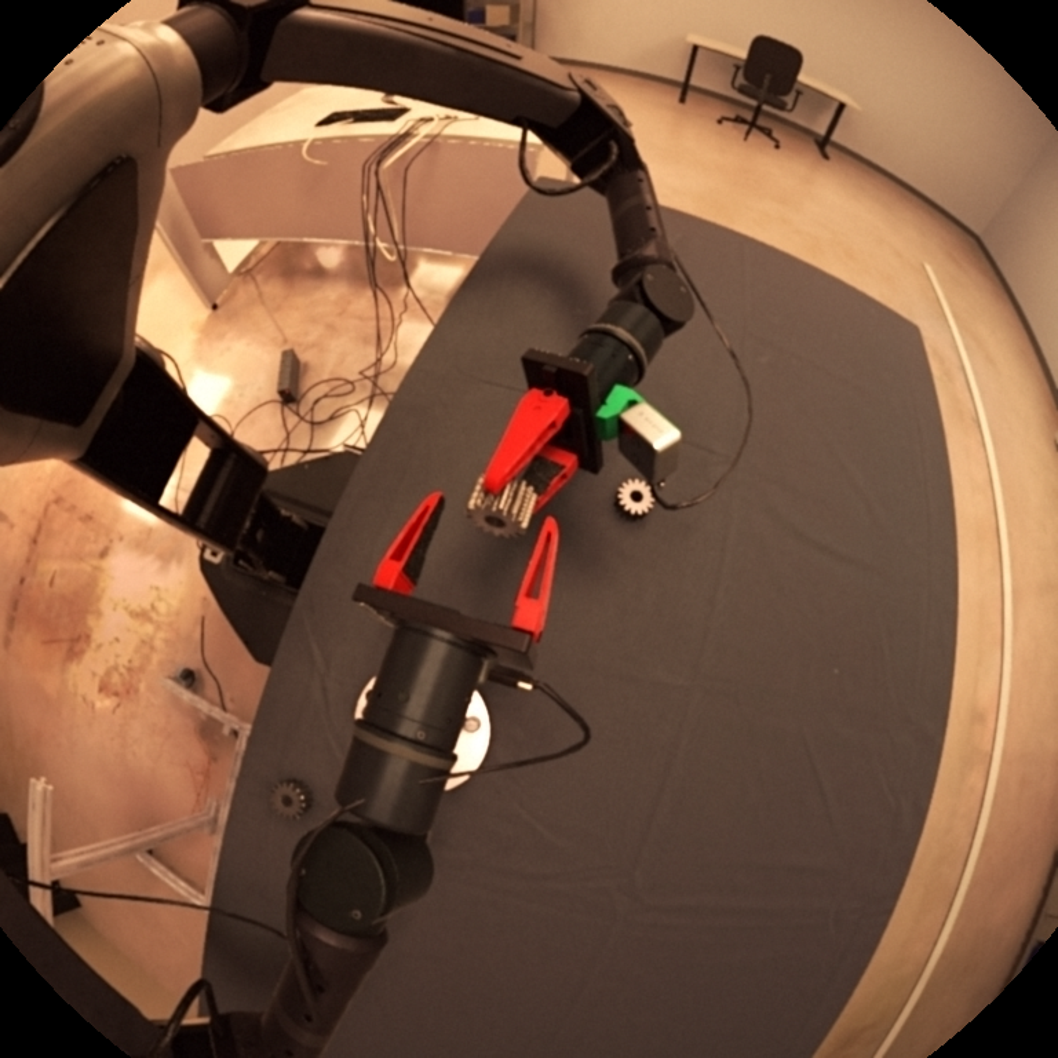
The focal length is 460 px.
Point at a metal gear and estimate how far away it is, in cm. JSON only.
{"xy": [499, 514], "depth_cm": 28.1}
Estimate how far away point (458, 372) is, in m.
0.559
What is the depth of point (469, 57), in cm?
24.3
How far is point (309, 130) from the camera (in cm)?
109.6
